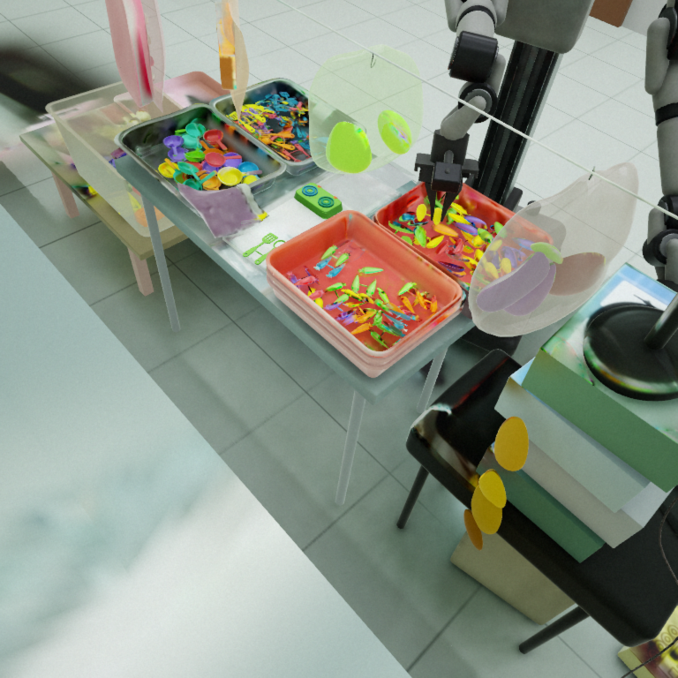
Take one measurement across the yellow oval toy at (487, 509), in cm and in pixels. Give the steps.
True size: about 5.0 cm
Edges: (471, 502), (502, 517)
Size in pixels = sqrt((502 - 471)^2 + (517 - 502)^2) = 34 px
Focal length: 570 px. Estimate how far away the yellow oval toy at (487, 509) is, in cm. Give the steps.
Depth = focal length * true size / size in pixels = 570 * 5.0 / 34 = 83.8 cm
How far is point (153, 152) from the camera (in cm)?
116.8
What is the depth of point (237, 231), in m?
1.015
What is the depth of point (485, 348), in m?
1.511
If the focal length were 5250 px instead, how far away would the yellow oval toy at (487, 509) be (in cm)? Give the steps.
Depth = focal length * true size / size in pixels = 5250 * 5.0 / 34 = 772.1 cm
